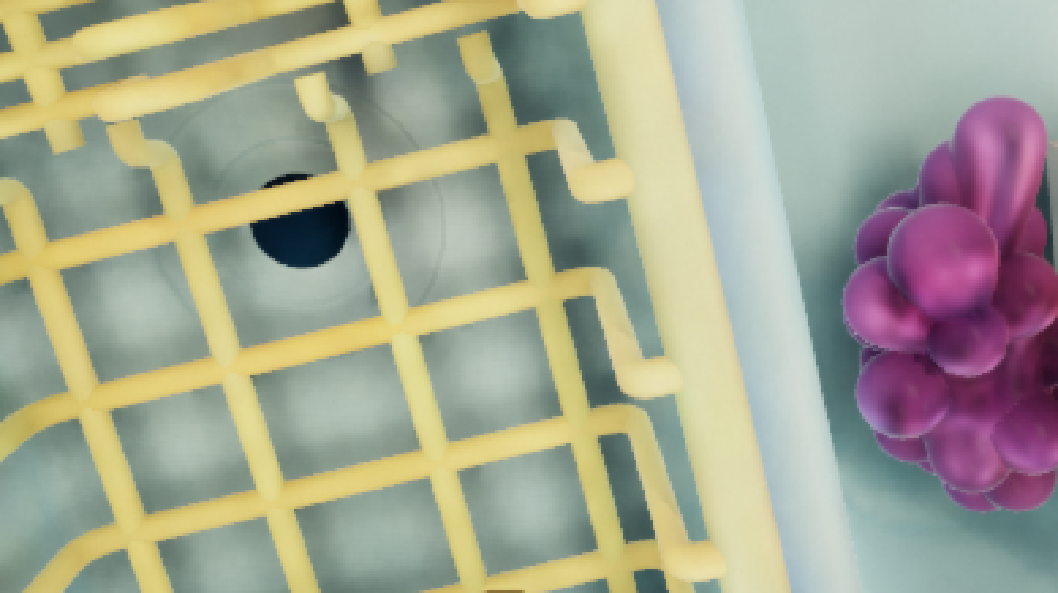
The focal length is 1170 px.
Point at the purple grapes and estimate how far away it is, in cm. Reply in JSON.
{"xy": [961, 314], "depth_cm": 16.6}
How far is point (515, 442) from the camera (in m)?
0.194
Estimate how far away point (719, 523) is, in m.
0.142
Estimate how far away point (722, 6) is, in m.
0.136
